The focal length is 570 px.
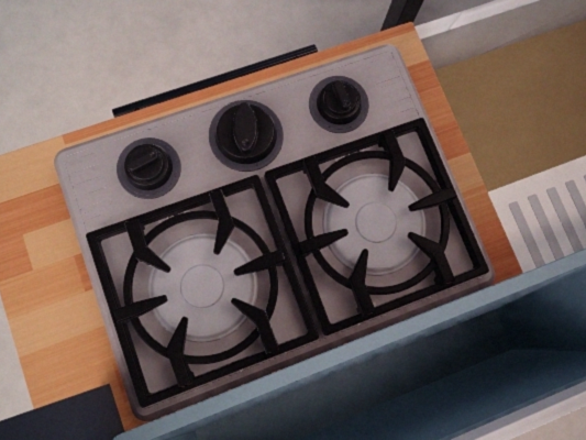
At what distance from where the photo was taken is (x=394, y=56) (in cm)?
47.1

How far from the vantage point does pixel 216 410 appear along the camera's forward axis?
0.255 meters

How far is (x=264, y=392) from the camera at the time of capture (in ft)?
0.846

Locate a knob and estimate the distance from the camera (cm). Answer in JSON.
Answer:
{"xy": [245, 133], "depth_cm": 43.0}

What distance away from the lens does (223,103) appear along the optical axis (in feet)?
1.497

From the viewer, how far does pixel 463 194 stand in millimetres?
464

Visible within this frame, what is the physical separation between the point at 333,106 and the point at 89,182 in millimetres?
197

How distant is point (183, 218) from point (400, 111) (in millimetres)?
194

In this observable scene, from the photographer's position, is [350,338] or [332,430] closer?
[332,430]

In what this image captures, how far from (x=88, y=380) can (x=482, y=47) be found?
481 mm

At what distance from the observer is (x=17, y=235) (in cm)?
44.2

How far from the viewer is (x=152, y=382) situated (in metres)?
0.414

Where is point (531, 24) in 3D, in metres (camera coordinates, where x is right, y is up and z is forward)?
(0.241, 0.197, 0.568)

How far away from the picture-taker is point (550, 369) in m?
0.302

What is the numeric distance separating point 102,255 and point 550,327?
1.015 ft

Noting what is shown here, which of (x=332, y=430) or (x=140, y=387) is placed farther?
(x=140, y=387)

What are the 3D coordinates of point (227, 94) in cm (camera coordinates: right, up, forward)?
(-5.4, 10.4, 47.1)
